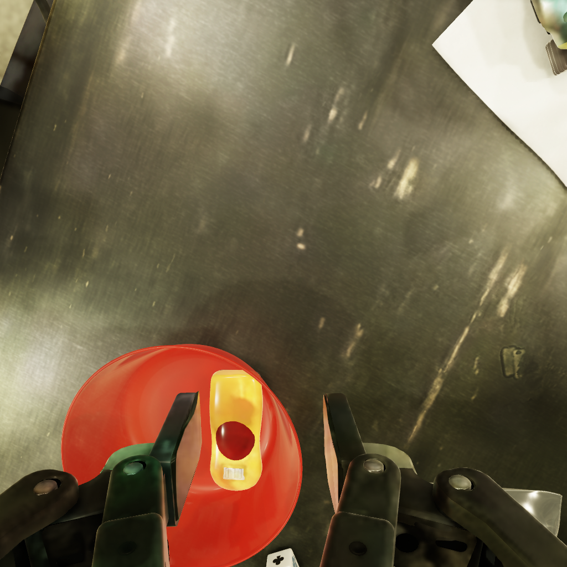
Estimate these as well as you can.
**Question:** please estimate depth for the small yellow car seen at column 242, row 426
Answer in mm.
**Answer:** 259

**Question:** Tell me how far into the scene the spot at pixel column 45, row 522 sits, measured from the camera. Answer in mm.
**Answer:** 100

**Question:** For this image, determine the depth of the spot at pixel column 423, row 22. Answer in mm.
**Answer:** 234

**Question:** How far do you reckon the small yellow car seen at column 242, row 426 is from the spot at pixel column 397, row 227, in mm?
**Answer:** 136

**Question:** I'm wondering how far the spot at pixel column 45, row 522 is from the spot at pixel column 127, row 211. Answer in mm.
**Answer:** 187

